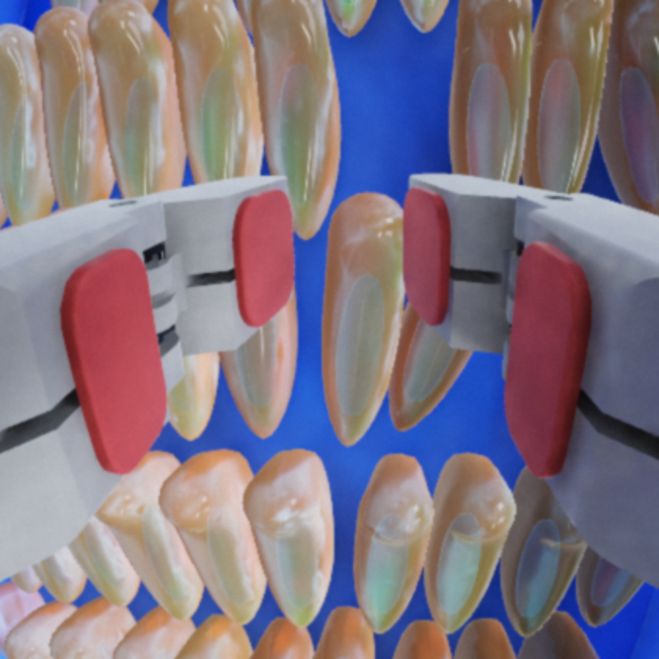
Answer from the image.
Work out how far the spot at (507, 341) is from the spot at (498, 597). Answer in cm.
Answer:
Taking depth into account, the spot at (507, 341) and the spot at (498, 597) are 16.6 centimeters apart.
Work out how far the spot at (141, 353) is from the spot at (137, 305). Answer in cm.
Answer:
Taking depth into account, the spot at (141, 353) and the spot at (137, 305) are 0.7 centimeters apart.
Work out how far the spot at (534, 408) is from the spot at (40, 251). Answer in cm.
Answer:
Taking depth into account, the spot at (534, 408) and the spot at (40, 251) are 6.7 centimeters apart.
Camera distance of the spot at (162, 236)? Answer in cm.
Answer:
From the lens, the spot at (162, 236) is about 9.4 centimeters away.
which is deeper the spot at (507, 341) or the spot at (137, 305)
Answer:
For the spot at (507, 341) versus the spot at (137, 305), the deeper object is the spot at (507, 341).
